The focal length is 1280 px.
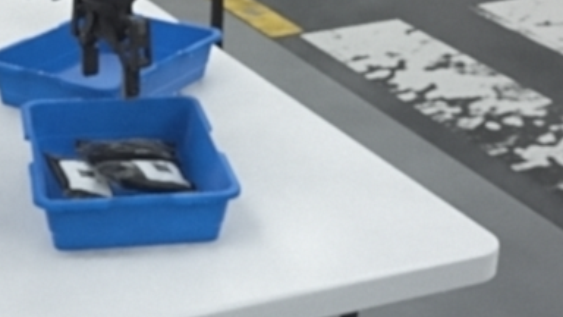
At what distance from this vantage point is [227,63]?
6.869ft

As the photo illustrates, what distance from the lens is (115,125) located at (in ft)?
5.67

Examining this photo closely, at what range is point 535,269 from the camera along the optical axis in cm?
314.0

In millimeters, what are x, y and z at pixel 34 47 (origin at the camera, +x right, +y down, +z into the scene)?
(-380, -170, 1950)

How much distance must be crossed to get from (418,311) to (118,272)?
1.61m

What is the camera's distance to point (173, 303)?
4.517ft

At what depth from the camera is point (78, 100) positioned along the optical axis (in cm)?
171.0

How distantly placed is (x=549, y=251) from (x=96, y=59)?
1.92m

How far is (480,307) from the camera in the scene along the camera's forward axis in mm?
2969

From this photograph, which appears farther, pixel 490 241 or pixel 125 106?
pixel 125 106

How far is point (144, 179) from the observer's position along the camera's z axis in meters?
1.57

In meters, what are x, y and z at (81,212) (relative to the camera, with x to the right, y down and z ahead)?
(-0.227, 0.061, 1.439)

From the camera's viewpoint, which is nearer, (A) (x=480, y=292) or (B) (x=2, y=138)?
(B) (x=2, y=138)

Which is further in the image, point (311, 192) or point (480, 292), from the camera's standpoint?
point (480, 292)

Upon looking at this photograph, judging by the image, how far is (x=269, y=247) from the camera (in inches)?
59.37

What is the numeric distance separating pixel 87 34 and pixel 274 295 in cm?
39.7

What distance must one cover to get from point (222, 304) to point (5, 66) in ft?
2.05
